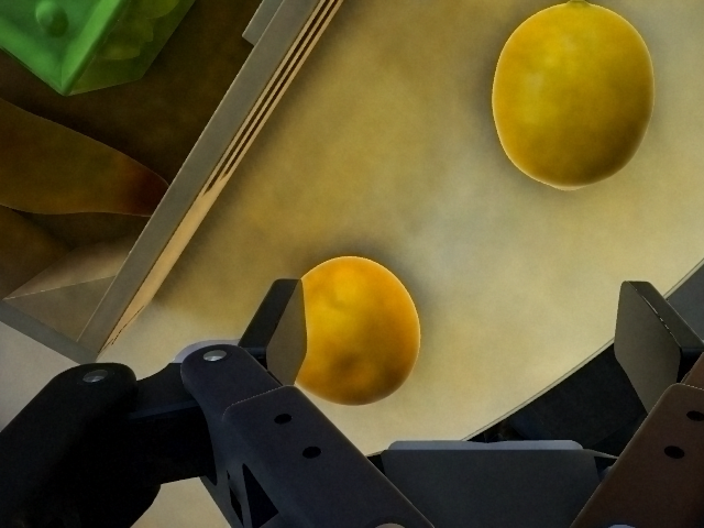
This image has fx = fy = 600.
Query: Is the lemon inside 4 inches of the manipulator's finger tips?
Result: yes
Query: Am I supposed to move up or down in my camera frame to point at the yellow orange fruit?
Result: down
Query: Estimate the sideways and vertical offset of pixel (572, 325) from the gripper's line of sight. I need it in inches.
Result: right 2.4 inches / down 2.3 inches
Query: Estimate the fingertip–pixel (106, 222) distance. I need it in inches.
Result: 6.4 inches
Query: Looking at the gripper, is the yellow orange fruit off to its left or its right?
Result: left
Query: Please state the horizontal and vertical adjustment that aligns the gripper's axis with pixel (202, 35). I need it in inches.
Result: left 3.5 inches / up 2.6 inches
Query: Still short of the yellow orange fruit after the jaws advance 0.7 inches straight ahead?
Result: yes
